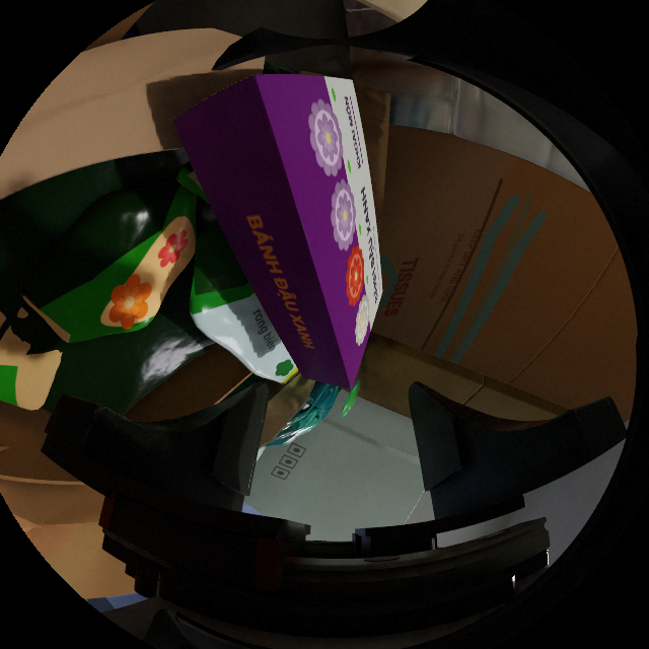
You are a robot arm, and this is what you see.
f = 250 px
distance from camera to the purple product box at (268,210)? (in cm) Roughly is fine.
11cm from the camera.
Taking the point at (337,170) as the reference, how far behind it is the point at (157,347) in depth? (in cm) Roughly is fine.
It's 9cm deeper.
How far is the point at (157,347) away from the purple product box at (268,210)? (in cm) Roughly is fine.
roughly 20cm
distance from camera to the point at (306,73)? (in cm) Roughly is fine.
About 14cm from the camera.
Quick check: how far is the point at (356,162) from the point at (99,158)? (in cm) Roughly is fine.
Around 16cm.
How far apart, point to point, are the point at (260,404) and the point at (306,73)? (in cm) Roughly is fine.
Around 26cm, point to point.
